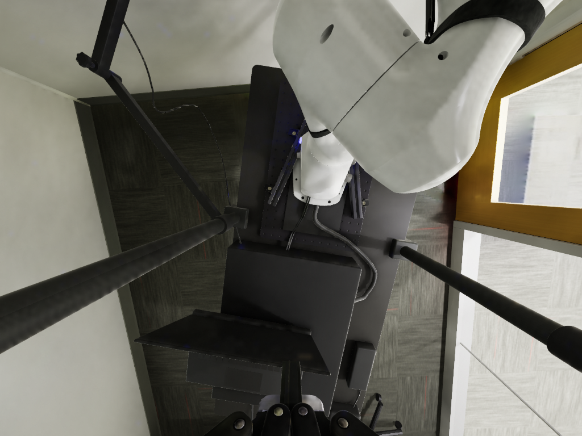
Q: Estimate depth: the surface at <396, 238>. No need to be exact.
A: 59 cm
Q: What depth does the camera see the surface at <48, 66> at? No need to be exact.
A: 96 cm
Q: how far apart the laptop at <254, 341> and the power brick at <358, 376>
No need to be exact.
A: 46 cm
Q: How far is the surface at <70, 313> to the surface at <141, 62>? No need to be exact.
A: 137 cm
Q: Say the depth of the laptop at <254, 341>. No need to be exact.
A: 40 cm
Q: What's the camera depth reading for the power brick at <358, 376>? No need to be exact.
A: 63 cm
